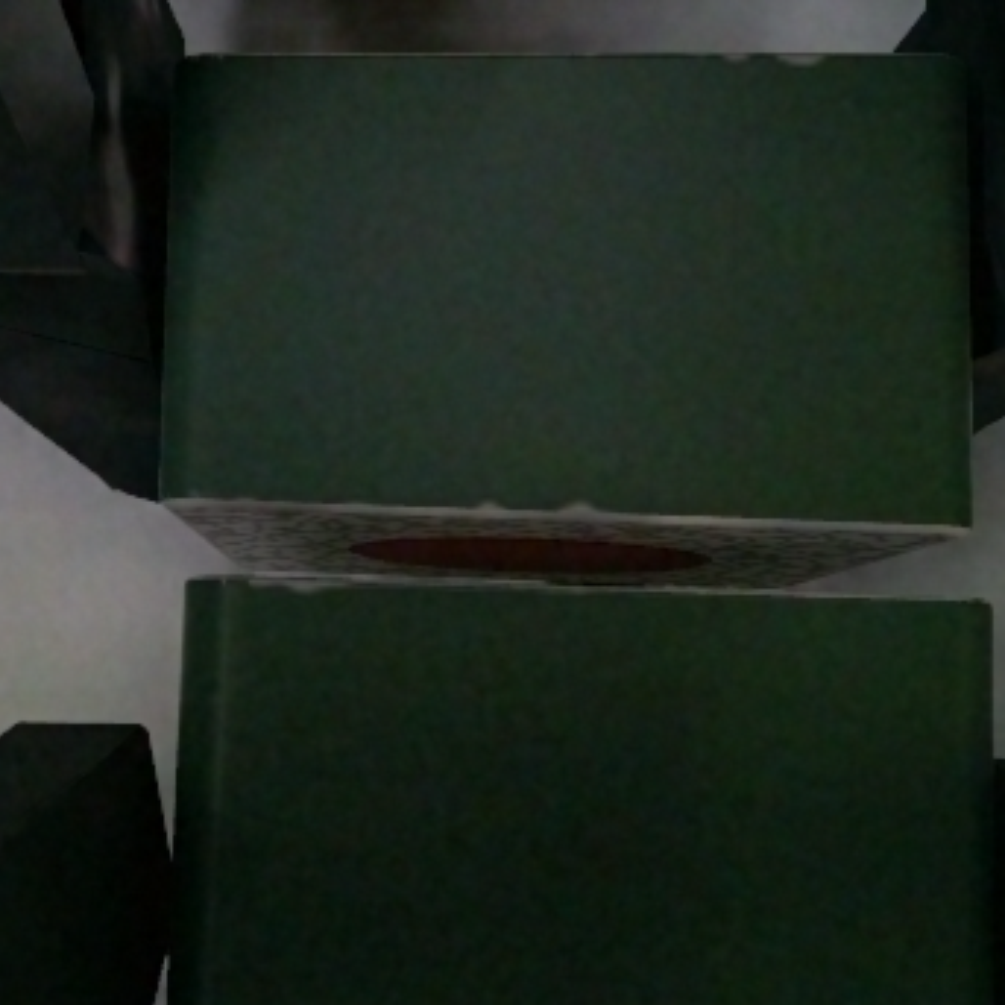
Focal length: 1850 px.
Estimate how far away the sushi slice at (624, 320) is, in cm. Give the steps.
Actual span ~ 3.6 cm
Endpoints: (164, 320), (969, 320)
Span in pixels = 969 - 164 = 805 px
Depth = focal length * actual span / span in pixels = 1850 * 3.6 / 805 = 8.3 cm
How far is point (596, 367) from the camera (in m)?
0.083
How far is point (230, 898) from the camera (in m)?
0.081
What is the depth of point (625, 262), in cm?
8.4
